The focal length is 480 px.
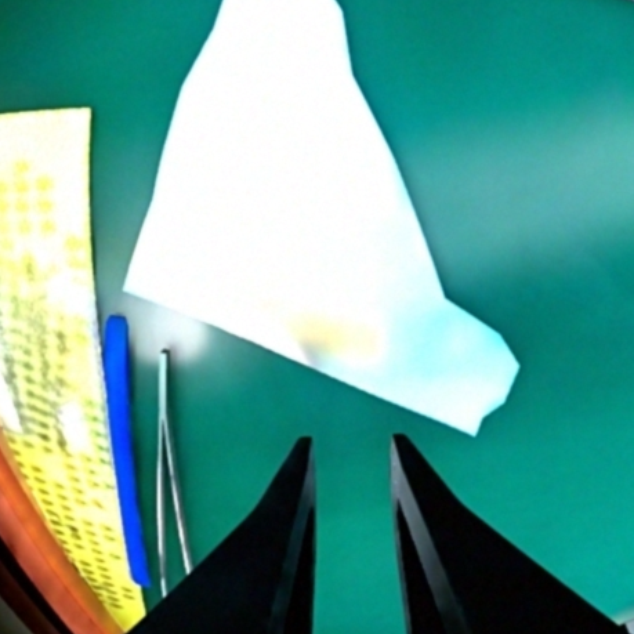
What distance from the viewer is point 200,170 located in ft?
0.403

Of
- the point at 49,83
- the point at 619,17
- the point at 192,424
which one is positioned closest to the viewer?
the point at 619,17

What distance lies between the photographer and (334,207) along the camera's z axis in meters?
0.122

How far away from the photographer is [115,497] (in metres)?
0.171

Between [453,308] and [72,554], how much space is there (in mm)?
207

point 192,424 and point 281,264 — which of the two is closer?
point 281,264

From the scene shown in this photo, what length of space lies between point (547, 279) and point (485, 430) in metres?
0.051

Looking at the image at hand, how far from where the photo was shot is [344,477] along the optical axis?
0.154m

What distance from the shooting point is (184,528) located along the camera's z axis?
0.170 meters

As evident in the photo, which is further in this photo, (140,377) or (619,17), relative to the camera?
(140,377)

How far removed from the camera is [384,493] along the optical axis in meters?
0.154

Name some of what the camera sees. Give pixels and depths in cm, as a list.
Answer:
- yellow sheet [32,235]: 13.6 cm
- metal tweezers [165,372]: 14.2 cm

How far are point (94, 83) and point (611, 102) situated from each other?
145 millimetres

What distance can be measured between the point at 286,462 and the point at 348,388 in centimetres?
5.3

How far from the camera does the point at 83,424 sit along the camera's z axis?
0.522 ft

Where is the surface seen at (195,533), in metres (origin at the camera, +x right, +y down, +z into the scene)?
(-0.050, 0.086, 0.174)

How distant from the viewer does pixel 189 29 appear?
0.364 feet

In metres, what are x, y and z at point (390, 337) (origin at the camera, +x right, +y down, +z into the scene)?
(0.021, 0.006, 0.133)
